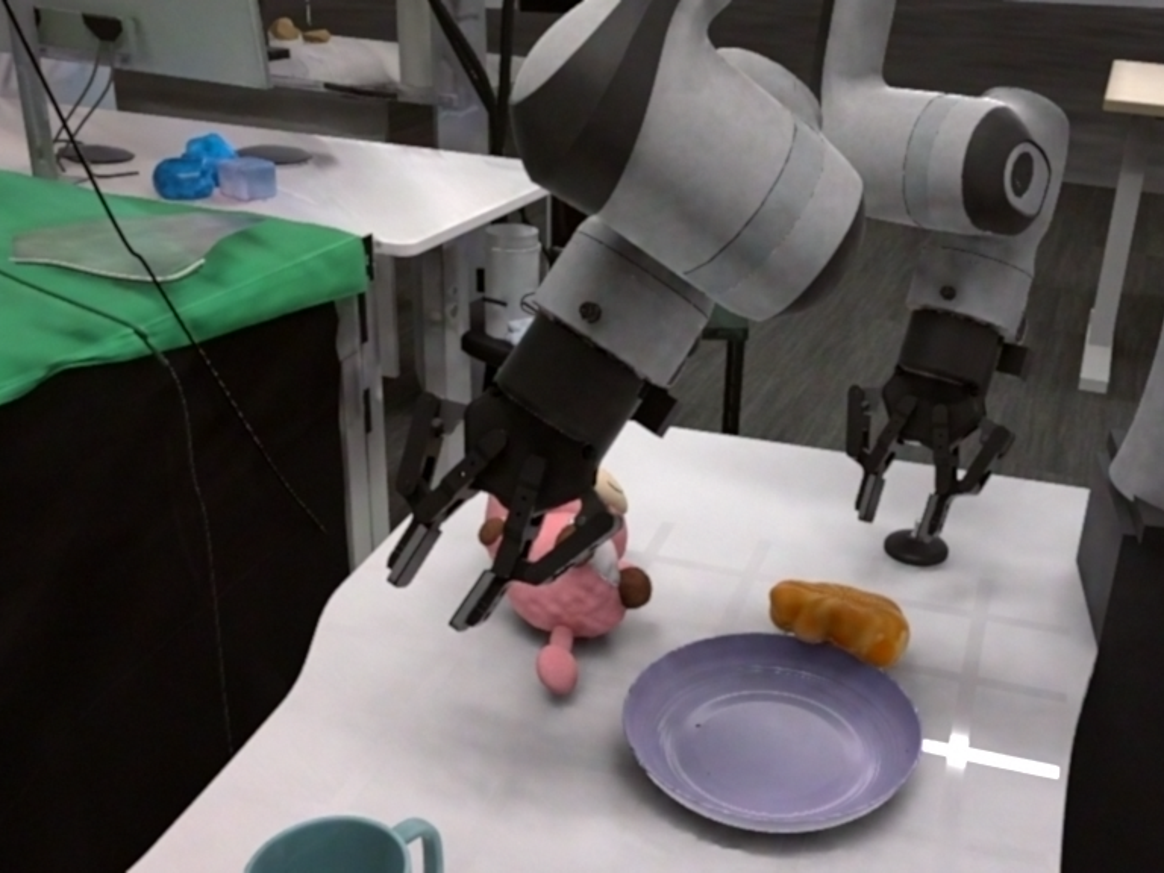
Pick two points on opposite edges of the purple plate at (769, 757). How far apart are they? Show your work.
Real size ≈ 19.5 cm
Edges: (624, 732), (922, 732)
Size in pixels = 922 − 624 = 298 px
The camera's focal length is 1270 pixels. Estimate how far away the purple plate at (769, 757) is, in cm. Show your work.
Depth = focal length × real size ÷ size in pixels = 1270 × 19.5 ÷ 298 = 83.1 cm
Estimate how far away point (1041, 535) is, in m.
1.139
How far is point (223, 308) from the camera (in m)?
1.321
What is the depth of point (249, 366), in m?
1.385
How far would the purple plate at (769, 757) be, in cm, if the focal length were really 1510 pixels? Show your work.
Depth = focal length × real size ÷ size in pixels = 1510 × 19.5 ÷ 298 = 98.8 cm
